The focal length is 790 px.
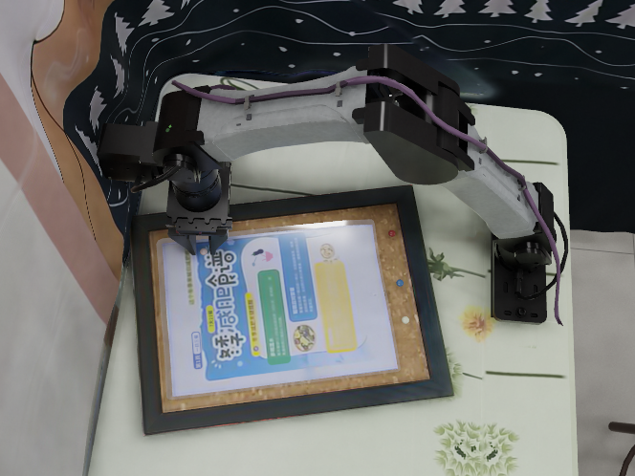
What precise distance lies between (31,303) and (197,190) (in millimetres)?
255

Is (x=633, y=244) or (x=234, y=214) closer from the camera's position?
(x=234, y=214)

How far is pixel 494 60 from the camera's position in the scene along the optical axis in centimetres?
112.2

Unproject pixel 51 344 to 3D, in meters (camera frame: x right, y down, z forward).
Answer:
(-0.261, 0.104, 0.772)

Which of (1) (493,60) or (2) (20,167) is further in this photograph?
(1) (493,60)

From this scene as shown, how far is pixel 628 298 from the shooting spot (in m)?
1.867

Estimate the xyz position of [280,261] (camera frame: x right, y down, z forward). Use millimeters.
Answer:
(-50, 32, 1067)

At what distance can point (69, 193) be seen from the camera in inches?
28.91

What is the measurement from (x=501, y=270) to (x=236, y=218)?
1.201 ft

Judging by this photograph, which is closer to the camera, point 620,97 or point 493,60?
point 493,60

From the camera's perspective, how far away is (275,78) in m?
1.249

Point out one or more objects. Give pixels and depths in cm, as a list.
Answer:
- cork board [426,334]: 104.0 cm

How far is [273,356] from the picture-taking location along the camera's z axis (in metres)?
1.023

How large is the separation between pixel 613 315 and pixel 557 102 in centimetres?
80.1

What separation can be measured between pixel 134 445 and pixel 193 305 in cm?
19.1

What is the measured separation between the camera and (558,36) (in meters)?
1.047

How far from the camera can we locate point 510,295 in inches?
41.30

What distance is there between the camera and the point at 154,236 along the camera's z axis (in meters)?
1.072
